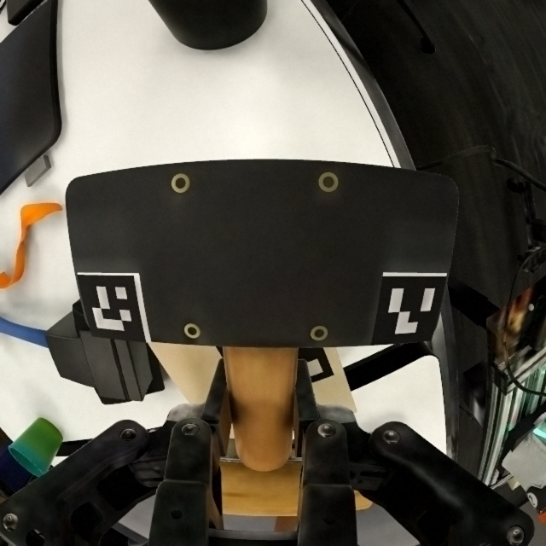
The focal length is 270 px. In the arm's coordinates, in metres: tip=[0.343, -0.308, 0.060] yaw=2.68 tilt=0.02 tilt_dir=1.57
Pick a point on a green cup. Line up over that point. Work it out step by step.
Green cup: pixel (47, 442)
Going straight down, the gripper lands at: (264, 341)
Gap right in the image ≈ -0.306 m
Gap up in the image ≈ -0.215 m
Image right, in the arm's axes = (cos(yaw), sin(yaw)) = (cos(2.68), sin(2.68)) = (-0.895, 0.445)
Image up, in the arm's axes = (-sin(yaw), cos(yaw)) = (-0.445, -0.895)
Move = gap right × image right + gap up × image up = -0.306 × (-0.895, 0.445) + (-0.215) × (-0.445, -0.895) = (0.370, 0.056) m
New position = tip + move = (0.343, -0.308) + (0.370, 0.056) = (0.713, -0.252) m
Length of the move = √(0.370² + 0.056²) = 0.374 m
Lined up already (within 0.02 m)? 0.374 ≥ 0.02, so no
